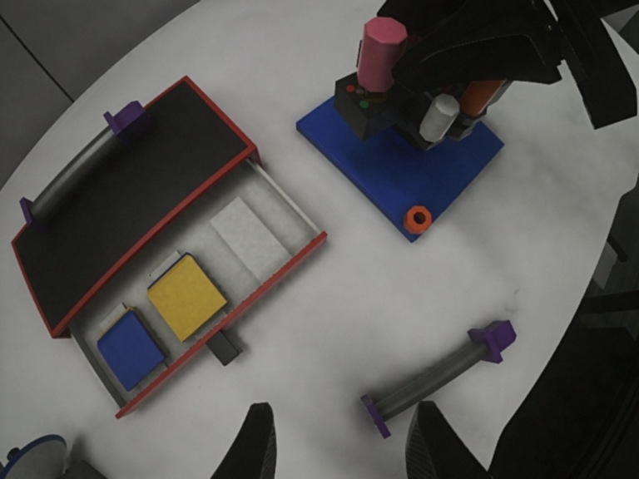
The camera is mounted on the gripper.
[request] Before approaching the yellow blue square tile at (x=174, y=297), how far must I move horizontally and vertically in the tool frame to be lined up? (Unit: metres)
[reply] The alignment correction needed for the yellow blue square tile at (x=174, y=297) in the gripper's frame is 0.118 metres left and 0.036 metres down.
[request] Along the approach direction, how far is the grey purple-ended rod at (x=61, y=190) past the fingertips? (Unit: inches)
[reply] The grey purple-ended rod at (x=61, y=190) is 5.7 inches ahead.
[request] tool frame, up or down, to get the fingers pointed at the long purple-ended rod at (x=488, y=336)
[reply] For pointing at the long purple-ended rod at (x=488, y=336), the required vertical shift in the end effector's frame is down.
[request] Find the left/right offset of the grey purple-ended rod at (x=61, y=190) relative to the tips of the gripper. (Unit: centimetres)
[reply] About 21.4 centimetres left, I think.
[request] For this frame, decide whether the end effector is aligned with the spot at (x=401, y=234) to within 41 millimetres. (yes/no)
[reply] No.
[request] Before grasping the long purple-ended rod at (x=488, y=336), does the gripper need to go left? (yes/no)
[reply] No.
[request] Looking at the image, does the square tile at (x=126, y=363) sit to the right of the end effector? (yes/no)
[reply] No.
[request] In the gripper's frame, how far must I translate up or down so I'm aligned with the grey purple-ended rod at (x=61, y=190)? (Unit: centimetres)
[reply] The up/down offset of the grey purple-ended rod at (x=61, y=190) from the tool axis, in the tool frame, is 5.1 centimetres up.
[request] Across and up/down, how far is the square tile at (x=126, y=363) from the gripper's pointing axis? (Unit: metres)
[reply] In gripper coordinates, pointing the fingers straight at the square tile at (x=126, y=363) calls for a shift of 0.160 metres left and 0.084 metres down.
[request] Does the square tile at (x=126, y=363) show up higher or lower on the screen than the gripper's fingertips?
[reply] In the shot, the square tile at (x=126, y=363) appears higher than the gripper's fingertips.
